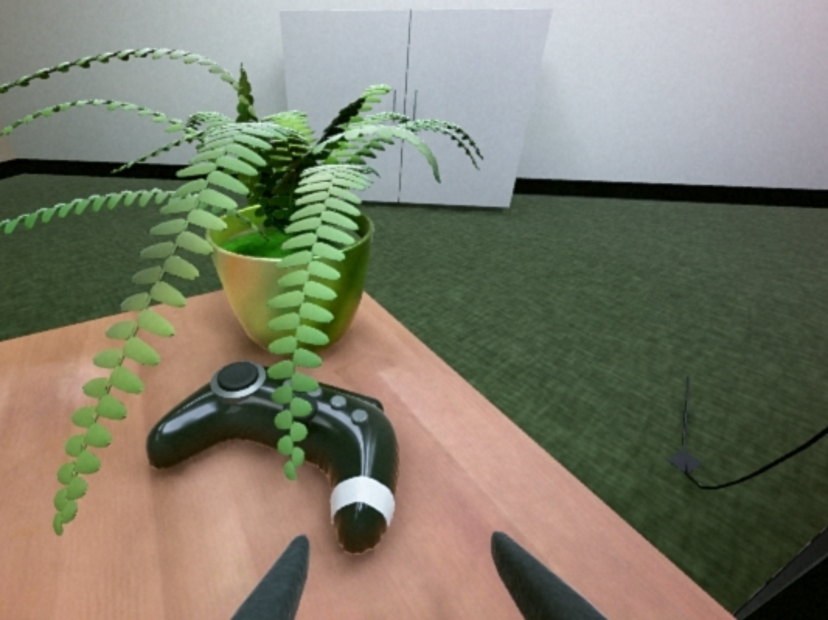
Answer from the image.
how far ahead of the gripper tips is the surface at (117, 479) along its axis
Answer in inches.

3.7 in.

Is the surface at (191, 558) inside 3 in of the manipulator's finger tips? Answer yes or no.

No.

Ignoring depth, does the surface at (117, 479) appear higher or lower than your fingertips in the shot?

Higher.

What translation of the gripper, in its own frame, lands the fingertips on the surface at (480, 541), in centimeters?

5.1 cm right, 3.5 cm down, 6.4 cm forward.

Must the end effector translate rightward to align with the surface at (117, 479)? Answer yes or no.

No.

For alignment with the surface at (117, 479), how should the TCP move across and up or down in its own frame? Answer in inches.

6.5 in left, 0.5 in down.

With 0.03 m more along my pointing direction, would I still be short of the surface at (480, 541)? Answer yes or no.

Yes.

